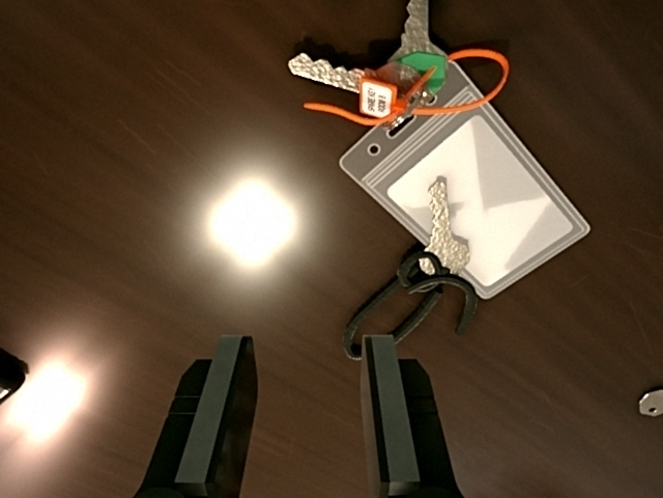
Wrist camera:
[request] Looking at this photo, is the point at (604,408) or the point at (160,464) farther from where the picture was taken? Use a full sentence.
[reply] Of the two, the point at (604,408) and the point at (160,464), the farther is the point at (604,408).
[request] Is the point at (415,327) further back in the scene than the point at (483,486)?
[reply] no
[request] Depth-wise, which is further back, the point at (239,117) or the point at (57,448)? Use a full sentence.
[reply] Comparing the point at (57,448) and the point at (239,117), the more distant object is the point at (57,448).
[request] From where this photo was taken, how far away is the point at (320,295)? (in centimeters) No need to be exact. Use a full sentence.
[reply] The camera is separated from the point at (320,295) by 25 cm.
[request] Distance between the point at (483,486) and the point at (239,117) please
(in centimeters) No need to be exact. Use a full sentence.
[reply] Measured point to point, the point at (483,486) and the point at (239,117) are 31 cm apart.
